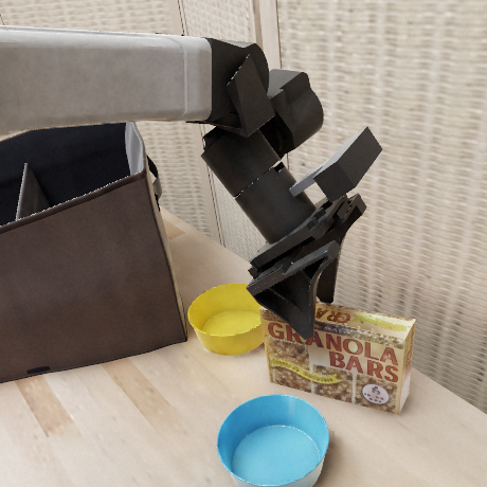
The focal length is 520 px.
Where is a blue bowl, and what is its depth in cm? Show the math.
Position in the image: (292, 444)
Opposite edges: (231, 476), (322, 415)
Span in the image = √((322 − 231)² + (476 − 415)²) = 110 px
Physical span ≈ 11.6 cm
Depth = focal length × physical span ÷ span in the image = 520 × 11.6 ÷ 110 = 54.8 cm
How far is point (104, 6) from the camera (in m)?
1.003
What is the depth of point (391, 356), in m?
0.537
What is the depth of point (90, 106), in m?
0.328
